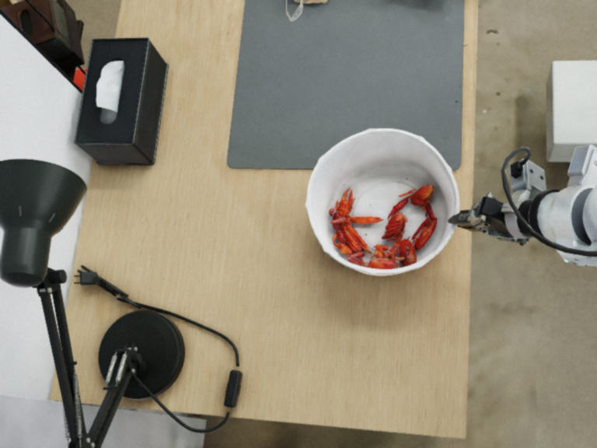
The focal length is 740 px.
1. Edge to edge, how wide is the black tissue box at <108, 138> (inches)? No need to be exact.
about 6 inches
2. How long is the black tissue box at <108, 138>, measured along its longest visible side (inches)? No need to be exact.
about 9 inches
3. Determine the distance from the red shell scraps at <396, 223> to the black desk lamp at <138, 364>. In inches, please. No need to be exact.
about 18 inches
